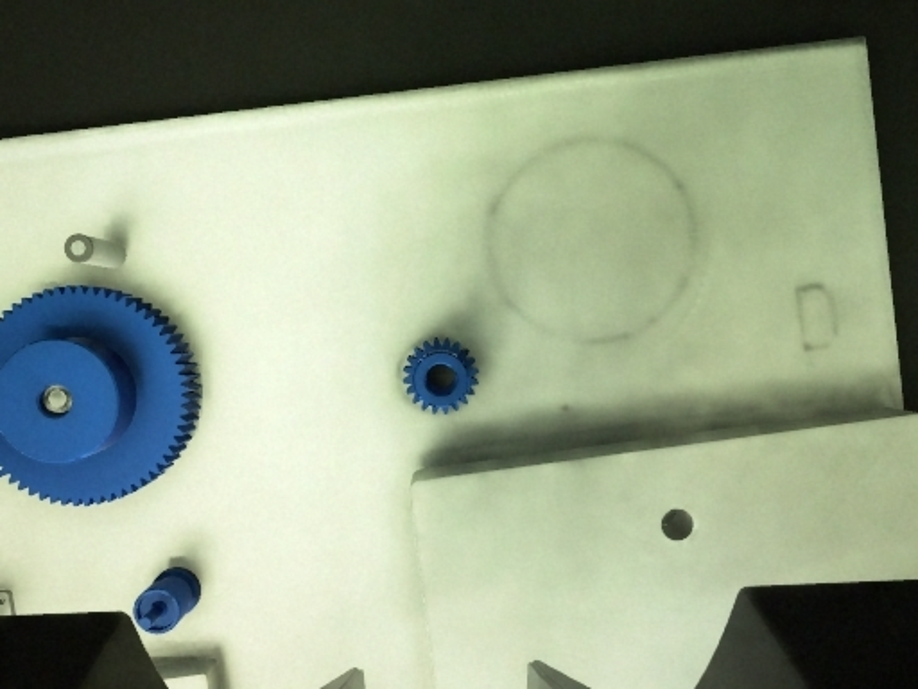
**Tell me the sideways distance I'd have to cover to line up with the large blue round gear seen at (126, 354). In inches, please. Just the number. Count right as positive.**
-3.5

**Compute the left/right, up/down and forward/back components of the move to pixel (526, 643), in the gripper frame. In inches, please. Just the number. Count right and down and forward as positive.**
[0.9, 0.9, 1.2]

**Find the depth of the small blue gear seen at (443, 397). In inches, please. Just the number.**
6.9

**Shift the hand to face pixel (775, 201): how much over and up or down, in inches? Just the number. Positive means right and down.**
[4.0, -3.5]

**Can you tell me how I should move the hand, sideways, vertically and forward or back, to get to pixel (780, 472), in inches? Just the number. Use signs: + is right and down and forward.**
[3.8, -0.8, 1.8]

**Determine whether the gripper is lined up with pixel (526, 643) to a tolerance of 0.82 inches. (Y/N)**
N.

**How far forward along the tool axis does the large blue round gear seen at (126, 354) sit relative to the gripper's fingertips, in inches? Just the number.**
2.6

